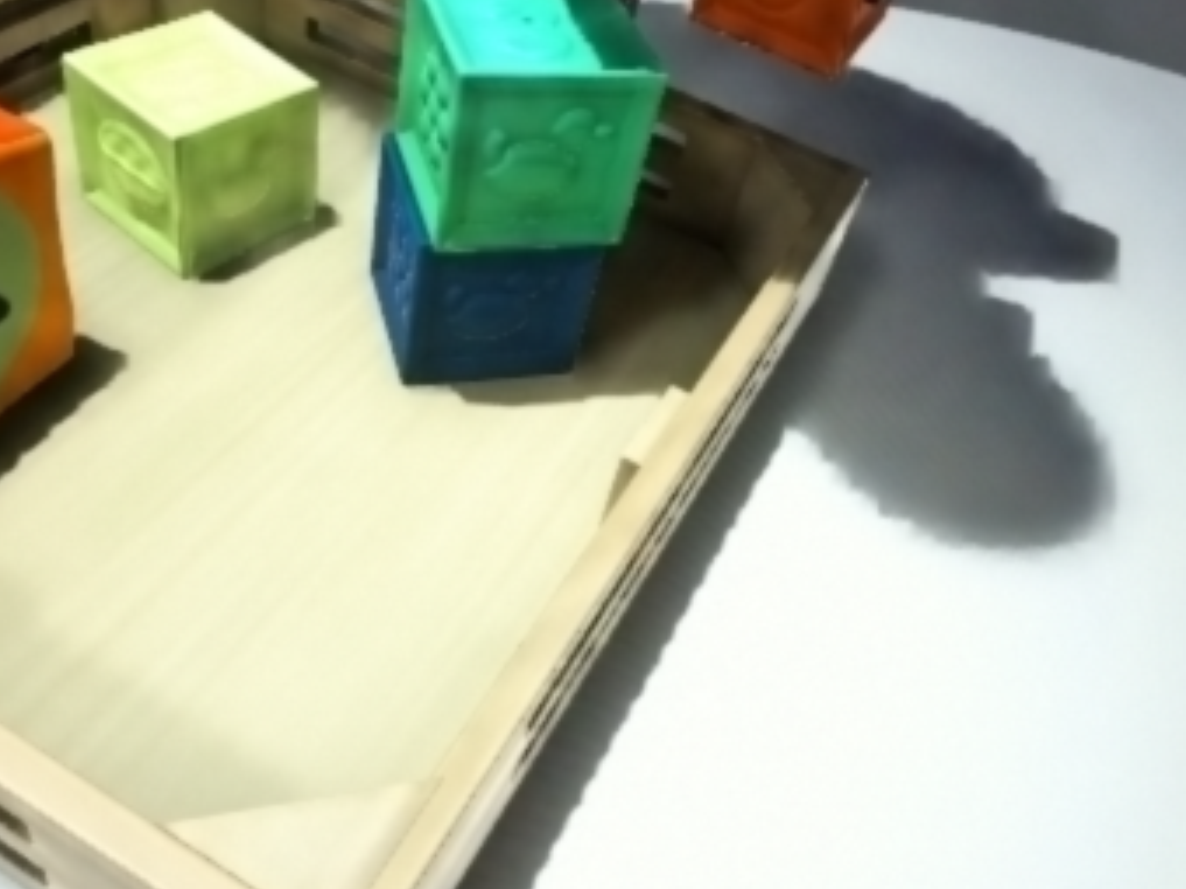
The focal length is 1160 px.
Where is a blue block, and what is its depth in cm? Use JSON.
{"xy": [421, 306], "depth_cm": 32.3}
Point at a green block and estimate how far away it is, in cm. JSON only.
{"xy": [568, 120], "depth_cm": 29.0}
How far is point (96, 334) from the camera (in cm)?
33.5
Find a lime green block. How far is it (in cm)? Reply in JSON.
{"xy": [145, 131], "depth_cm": 33.7}
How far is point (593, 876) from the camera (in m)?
0.256
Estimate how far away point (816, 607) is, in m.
0.321
